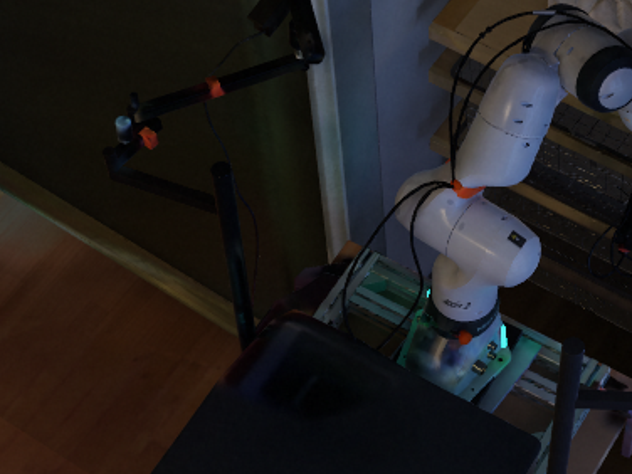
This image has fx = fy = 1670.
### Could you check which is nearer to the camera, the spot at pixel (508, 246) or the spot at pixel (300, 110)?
spot at pixel (508, 246)

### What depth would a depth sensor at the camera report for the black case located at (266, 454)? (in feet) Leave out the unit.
8.8

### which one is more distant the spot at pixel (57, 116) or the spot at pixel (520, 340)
spot at pixel (57, 116)

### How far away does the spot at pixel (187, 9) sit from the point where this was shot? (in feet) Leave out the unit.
10.0

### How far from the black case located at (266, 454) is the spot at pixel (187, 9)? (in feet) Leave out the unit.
2.8

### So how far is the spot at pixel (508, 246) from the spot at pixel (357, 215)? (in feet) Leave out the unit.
2.5

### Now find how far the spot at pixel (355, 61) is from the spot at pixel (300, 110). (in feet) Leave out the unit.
0.6

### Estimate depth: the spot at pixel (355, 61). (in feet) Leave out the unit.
9.6

